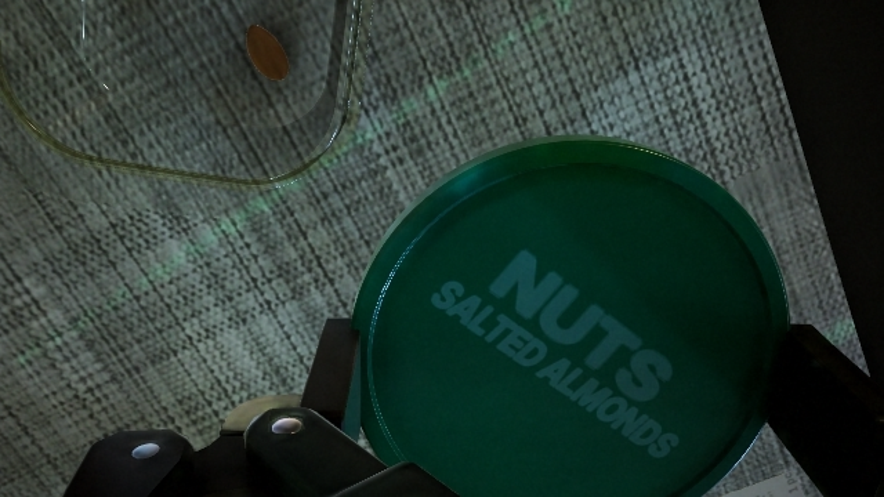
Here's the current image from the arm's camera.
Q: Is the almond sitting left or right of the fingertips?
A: left
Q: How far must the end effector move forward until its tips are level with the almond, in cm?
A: It's 6.3 cm.
